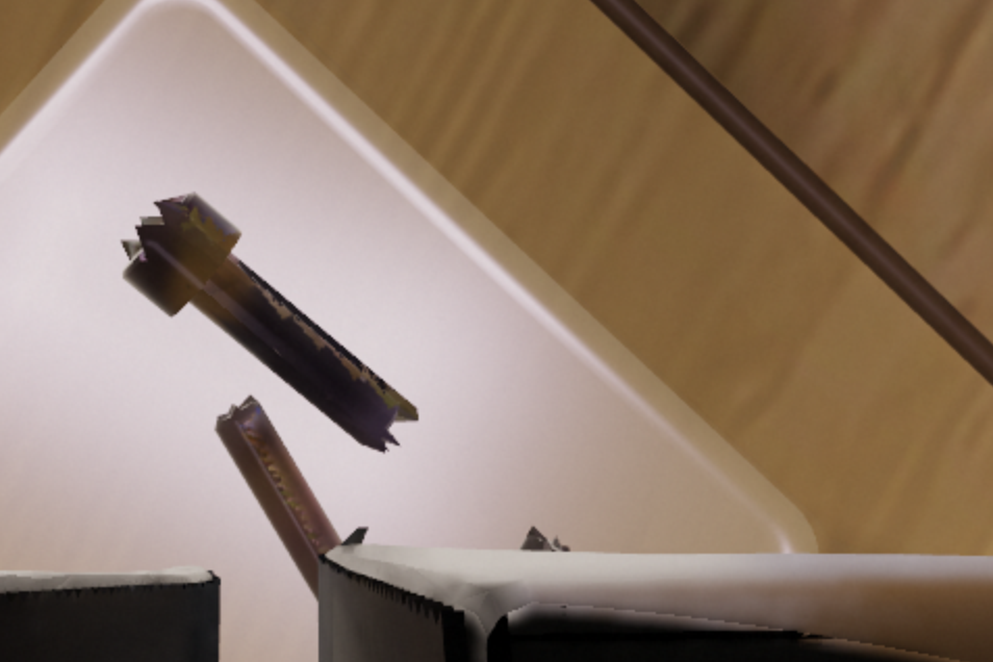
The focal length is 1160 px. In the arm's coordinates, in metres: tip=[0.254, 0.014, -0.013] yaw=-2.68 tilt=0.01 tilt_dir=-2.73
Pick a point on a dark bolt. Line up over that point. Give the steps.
Dark bolt: pixel (175, 238)
Where the gripper would land: (291, 487)
Error right in the picture ~ -0.011 m
Error up in the picture ~ 0.027 m
Picture right, in the arm's axes = (cos(yaw), sin(yaw)) = (cos(-2.68), sin(-2.68)) = (-0.895, -0.445)
Picture up, in the arm's axes = (-sin(yaw), cos(yaw)) = (0.445, -0.895)
Move = error right * picture right + error up * picture up = -0.011 * (-0.895, -0.445) + 0.027 * (0.445, -0.895) = (0.022, -0.019) m
Goal = tip + move = (0.254, 0.014) + (0.022, -0.019) = (0.276, -0.005) m
Length of the move = sqrt(0.022**2 + (-0.019)**2) = 0.029 m
Lined up before the move (within 0.02 m)? 0.029 >= 0.02, so no
